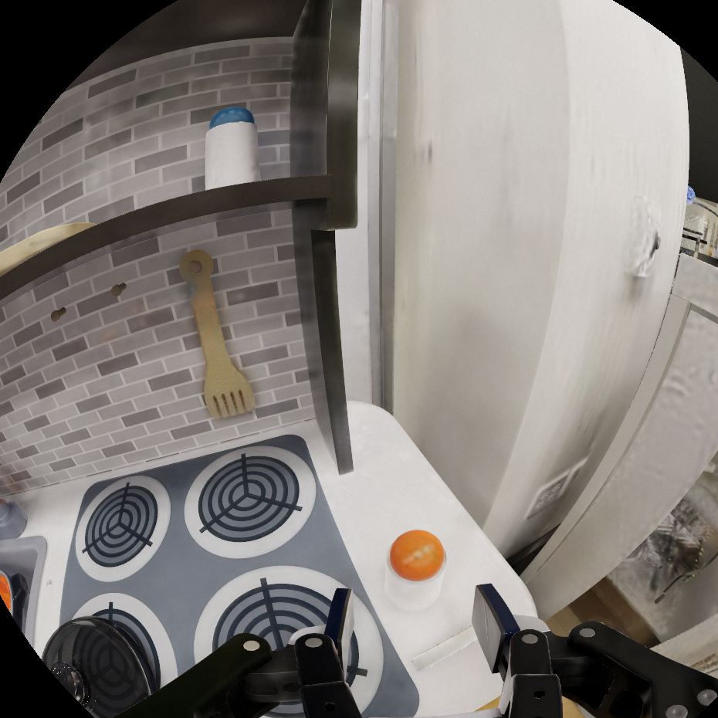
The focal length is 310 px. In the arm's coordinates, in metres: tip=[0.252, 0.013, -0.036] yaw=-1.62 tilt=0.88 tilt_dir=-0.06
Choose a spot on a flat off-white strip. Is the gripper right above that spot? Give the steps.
Flat off-white strip: pixel (435, 654)
Where the gripper would land: (409, 627)
Gap right in the picture ≈ 0.014 m
Gap up in the picture ≈ -0.018 m
Picture right, in the arm's axes = (cos(yaw), sin(yaw)) = (cos(-1.62), sin(-1.62)) = (-0.049, -0.999)
Picture up, in the arm's axes = (-sin(yaw), cos(yaw)) = (0.999, -0.049)
Move = gap right * picture right + gap up * picture up = 0.014 * (-0.049, -0.999) + (-0.018) * (0.999, -0.049) = (-0.019, -0.013) m
Goal = tip + move = (0.252, 0.013) + (-0.019, -0.013) = (0.233, 0.000) m
Distance to move = sqrt((-0.019)^2 + (-0.013)^2) = 0.023 m
Lined up (within 0.02 m)? 0.023 >= 0.02, so no
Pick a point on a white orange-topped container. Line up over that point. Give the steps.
White orange-topped container: pixel (408, 585)
Where the gripper would land: (409, 627)
Gap right in the picture ≈ -0.002 m
Gap up in the picture ≈ 0.013 m
Picture right, in the arm's axes = (cos(yaw), sin(yaw)) = (cos(-1.62), sin(-1.62)) = (-0.049, -0.999)
Picture up, in the arm's axes = (-sin(yaw), cos(yaw)) = (0.999, -0.049)
Move = gap right * picture right + gap up * picture up = -0.002 * (-0.049, -0.999) + 0.013 * (0.999, -0.049) = (0.013, 0.001) m
Goal = tip + move = (0.252, 0.013) + (0.013, 0.001) = (0.265, 0.014) m
Distance to move = sqrt(0.013^2 + 0.001^2) = 0.013 m
Lined up already (within 0.02 m)? 0.013 < 0.02, so yes
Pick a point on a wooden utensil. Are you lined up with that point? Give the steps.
Wooden utensil: pixel (231, 390)
Where the gripper would land: (409, 627)
Gap right in the picture ≈ -0.150 m
Gap up in the picture ≈ 0.160 m
Picture right, in the arm's axes = (cos(yaw), sin(yaw)) = (cos(-1.62), sin(-1.62)) = (-0.049, -0.999)
Picture up, in the arm's axes = (-sin(yaw), cos(yaw)) = (0.999, -0.049)
Move = gap right * picture right + gap up * picture up = -0.150 * (-0.049, -0.999) + 0.160 * (0.999, -0.049) = (0.167, 0.142) m
Goal = tip + move = (0.252, 0.013) + (0.167, 0.142) = (0.419, 0.155) m
Distance to move = sqrt(0.167^2 + 0.142^2) = 0.219 m
Lined up (within 0.02 m)? 0.219 >= 0.02, so no
